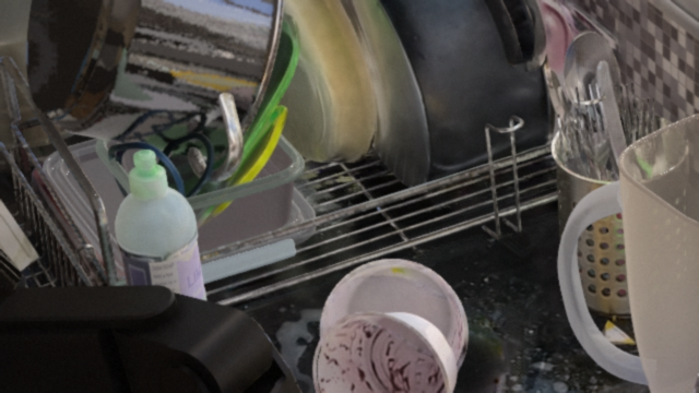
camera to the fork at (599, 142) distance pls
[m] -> 1.99 metres
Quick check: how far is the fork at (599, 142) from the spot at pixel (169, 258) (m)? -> 0.41 metres
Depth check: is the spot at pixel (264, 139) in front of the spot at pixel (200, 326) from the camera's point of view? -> No
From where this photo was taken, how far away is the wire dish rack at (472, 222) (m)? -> 2.06 metres
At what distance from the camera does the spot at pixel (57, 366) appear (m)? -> 1.76 metres
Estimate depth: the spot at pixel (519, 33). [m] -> 1.98 metres
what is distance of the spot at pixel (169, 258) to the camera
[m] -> 1.79 metres
